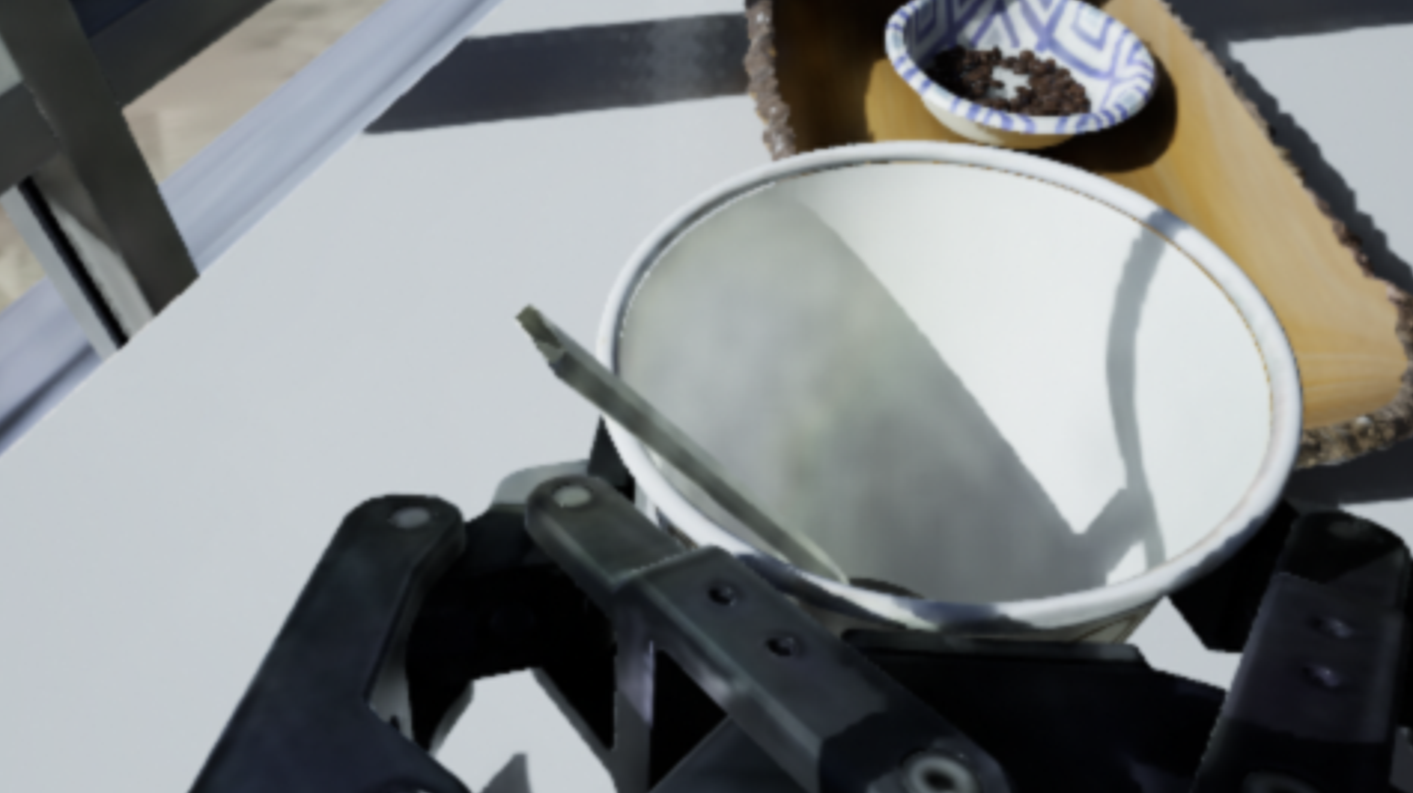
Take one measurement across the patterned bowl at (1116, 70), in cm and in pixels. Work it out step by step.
Physical size ≈ 14.8 cm
Opposite edges: (892, 65), (1153, 65)
Apparent size = 1153 − 892 = 261 px
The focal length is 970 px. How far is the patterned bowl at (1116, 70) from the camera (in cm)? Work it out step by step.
Depth = focal length × physical size / apparent size = 970 × 14.8 / 261 = 55.0 cm
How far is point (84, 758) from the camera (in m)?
0.351
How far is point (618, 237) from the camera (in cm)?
52.7
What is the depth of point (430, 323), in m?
0.485
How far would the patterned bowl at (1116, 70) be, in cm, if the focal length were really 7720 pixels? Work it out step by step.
Depth = focal length × physical size / apparent size = 7720 × 14.8 / 261 = 437.8 cm
